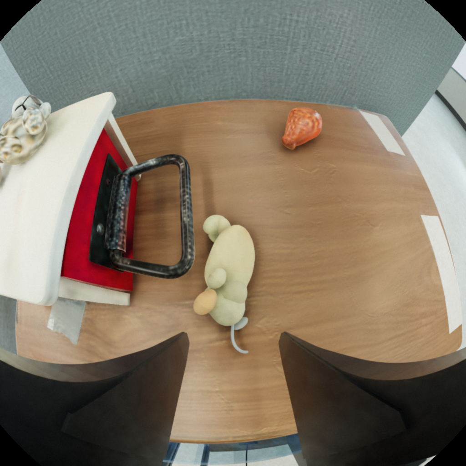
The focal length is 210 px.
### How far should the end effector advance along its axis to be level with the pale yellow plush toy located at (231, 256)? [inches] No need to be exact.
~2 inches

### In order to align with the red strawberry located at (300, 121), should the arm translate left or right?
Right

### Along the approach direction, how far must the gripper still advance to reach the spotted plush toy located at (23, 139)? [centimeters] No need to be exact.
~3 centimeters

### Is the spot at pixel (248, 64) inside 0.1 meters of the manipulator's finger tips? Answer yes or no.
No

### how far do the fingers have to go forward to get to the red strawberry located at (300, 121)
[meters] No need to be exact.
~0.16 meters

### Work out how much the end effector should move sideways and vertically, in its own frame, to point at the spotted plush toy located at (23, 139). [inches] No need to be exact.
5 inches left; 5 inches up

